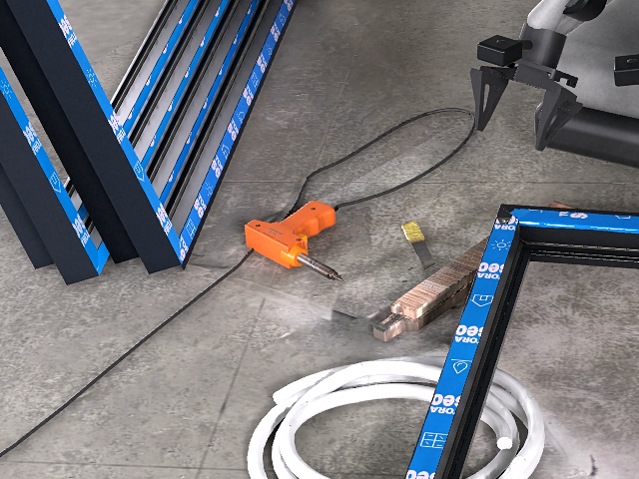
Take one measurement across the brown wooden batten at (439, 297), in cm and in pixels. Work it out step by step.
Actual size ~ 4.8 cm
Endpoints: (426, 278), (448, 309)
Size in pixels = sqrt((448 - 426)**2 + (309 - 278)**2) = 38 px
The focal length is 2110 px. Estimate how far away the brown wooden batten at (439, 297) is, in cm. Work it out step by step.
Depth = focal length * actual size / size in pixels = 2110 * 4.8 / 38 = 266.5 cm
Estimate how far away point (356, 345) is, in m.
2.54
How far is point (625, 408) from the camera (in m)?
2.38
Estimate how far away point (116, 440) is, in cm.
241.5
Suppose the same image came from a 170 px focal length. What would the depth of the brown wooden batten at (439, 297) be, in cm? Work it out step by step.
Depth = focal length * actual size / size in pixels = 170 * 4.8 / 38 = 21.5 cm
